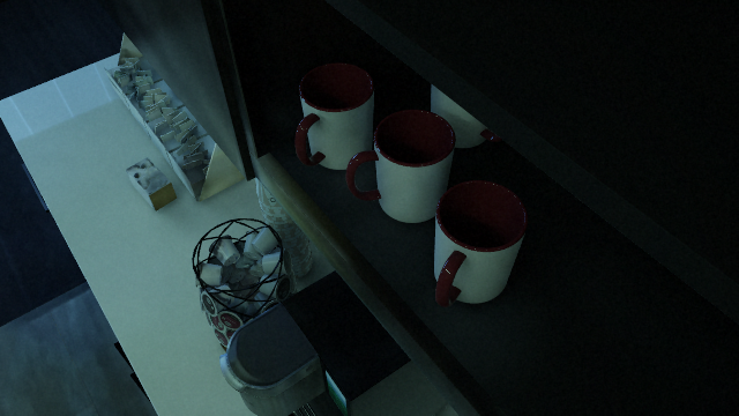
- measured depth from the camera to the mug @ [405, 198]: 62.6cm
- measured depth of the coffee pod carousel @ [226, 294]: 106.4cm
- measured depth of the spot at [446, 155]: 59.2cm
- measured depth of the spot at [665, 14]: 35.4cm
